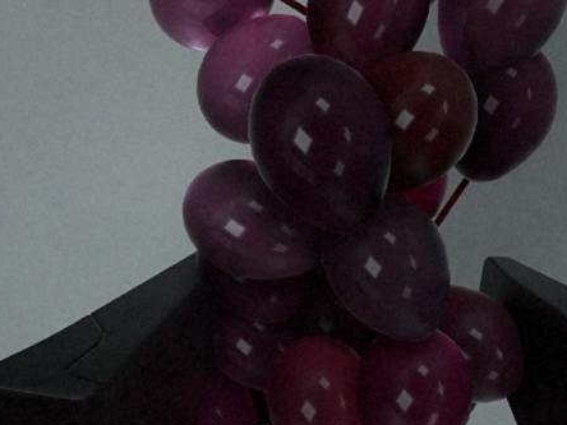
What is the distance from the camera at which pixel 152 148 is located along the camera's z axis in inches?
8.79

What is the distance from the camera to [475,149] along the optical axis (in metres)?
0.086

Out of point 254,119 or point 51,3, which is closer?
point 254,119

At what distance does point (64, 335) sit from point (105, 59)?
171 millimetres

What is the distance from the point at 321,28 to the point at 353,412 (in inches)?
2.21

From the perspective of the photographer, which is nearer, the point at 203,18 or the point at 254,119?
the point at 254,119

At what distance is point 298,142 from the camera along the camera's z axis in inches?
2.44

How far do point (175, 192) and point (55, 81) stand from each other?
0.209ft

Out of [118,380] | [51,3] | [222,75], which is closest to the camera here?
[118,380]

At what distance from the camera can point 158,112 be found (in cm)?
21.9

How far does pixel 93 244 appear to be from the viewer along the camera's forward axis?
23.9 centimetres

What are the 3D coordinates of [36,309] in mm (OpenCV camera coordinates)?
(-104, 41, 254)

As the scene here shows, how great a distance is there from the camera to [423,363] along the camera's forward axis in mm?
80

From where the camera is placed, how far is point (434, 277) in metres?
0.075

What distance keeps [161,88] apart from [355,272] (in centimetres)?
16.1

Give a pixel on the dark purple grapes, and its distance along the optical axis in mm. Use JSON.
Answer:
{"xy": [330, 375], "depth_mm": 87}

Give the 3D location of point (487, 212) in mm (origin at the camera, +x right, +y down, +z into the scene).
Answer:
(70, 0, 195)

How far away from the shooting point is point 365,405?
0.276 ft
